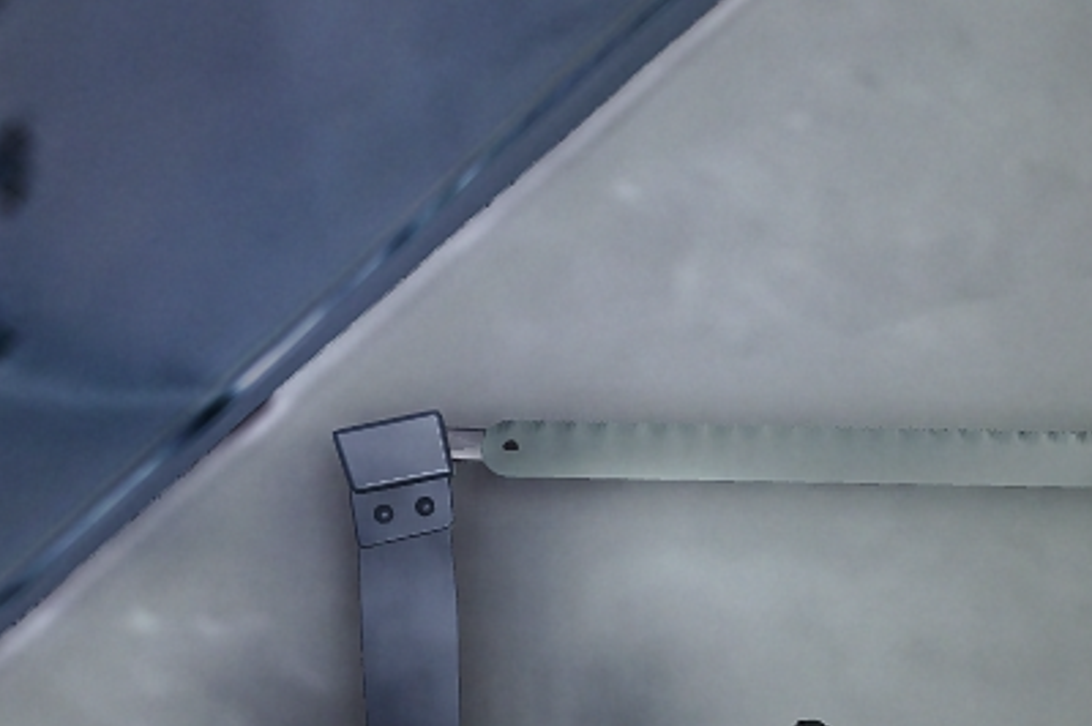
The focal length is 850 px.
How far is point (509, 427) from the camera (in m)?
0.17
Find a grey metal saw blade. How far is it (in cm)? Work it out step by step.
Position in the image: (954, 465)
Endpoints: (866, 482), (867, 425)
Size in pixels = √((867 - 866)² + (482 - 425)²) = 57 px
Actual size ≈ 1.2 cm
Distance from the camera = focal length × actual size / size in pixels = 850 × 1.2 / 57 = 17.9 cm
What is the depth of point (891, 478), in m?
0.17
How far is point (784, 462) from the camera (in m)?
0.17
